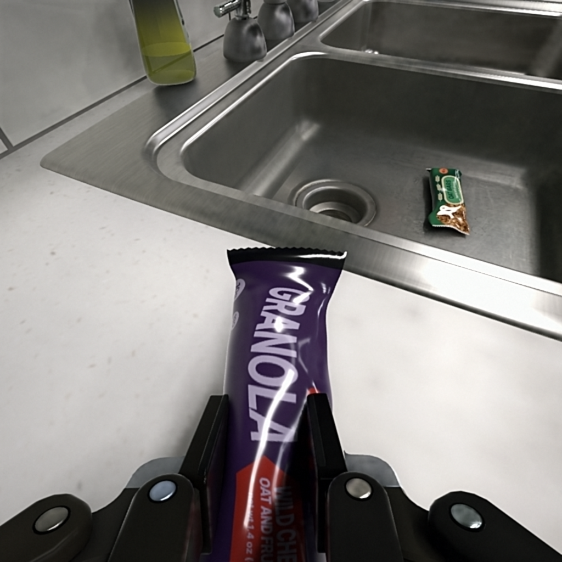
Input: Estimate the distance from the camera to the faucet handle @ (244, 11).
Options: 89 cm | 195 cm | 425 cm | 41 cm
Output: 41 cm
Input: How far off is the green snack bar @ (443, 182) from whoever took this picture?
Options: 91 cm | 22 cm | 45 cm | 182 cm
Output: 45 cm
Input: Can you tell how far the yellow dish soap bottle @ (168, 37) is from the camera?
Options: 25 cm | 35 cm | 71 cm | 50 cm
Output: 35 cm
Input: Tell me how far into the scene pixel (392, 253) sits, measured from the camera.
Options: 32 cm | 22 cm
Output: 22 cm
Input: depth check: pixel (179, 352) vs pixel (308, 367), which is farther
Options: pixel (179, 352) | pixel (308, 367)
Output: pixel (179, 352)
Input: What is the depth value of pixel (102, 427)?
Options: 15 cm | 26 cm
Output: 15 cm
